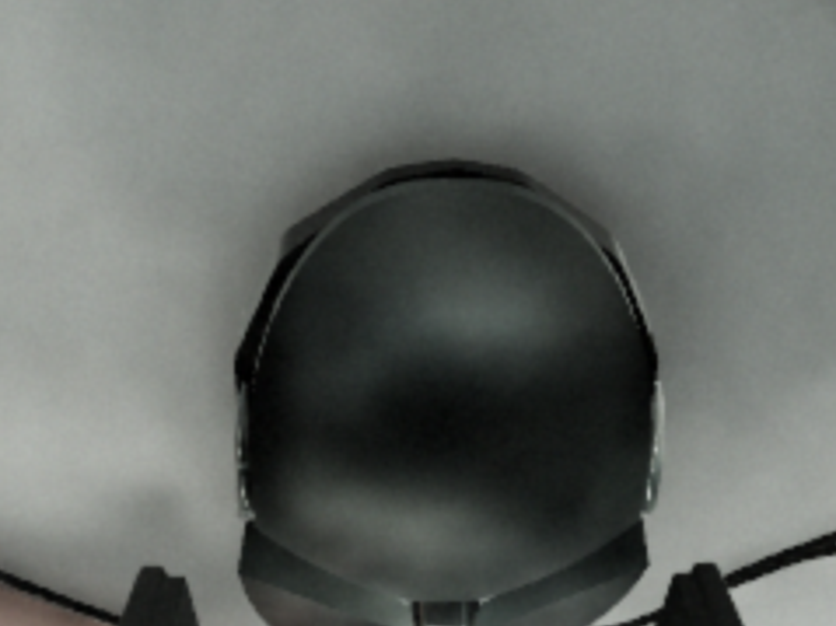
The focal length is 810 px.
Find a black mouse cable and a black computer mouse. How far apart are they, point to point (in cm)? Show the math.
Black mouse cable: at (820, 543), depth ≈ 17.2 cm
Black computer mouse: at (498, 449), depth ≈ 9.5 cm
Gap in the image plane ≈ 9.3 cm
Depth gap = 17.2 - 9.5 = 7.7 cm
Straight-line distance = √(gap in the image plane² + depth gap²) = √(9.3² + 7.7²) = 12.1 cm
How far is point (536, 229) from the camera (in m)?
0.090
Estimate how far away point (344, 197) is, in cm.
9.7
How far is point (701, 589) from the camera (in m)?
0.111
